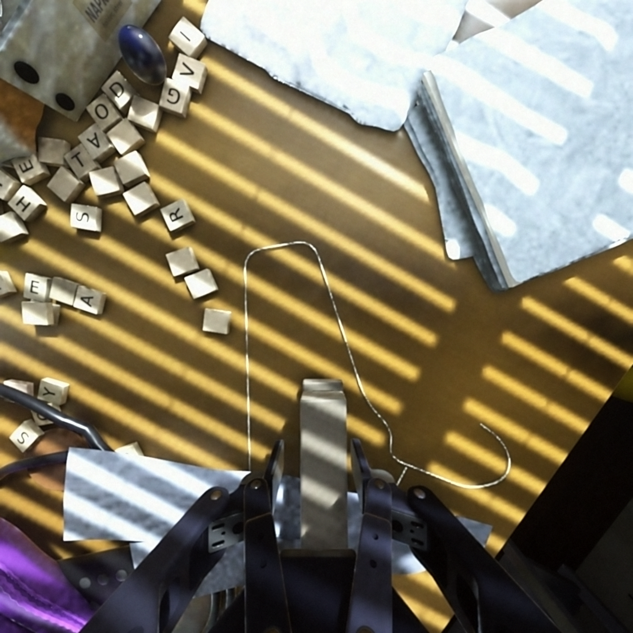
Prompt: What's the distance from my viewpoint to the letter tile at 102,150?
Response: 5.8 in

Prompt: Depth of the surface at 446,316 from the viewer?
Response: 6.2 in

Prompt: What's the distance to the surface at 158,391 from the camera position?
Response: 6.7 in

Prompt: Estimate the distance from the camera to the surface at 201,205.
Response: 6.1 in

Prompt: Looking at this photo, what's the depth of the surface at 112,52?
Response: 5.5 in

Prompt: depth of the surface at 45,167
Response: 6.0 in

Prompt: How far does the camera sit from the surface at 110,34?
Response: 5.3 in

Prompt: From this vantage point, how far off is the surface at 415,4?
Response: 5.4 in

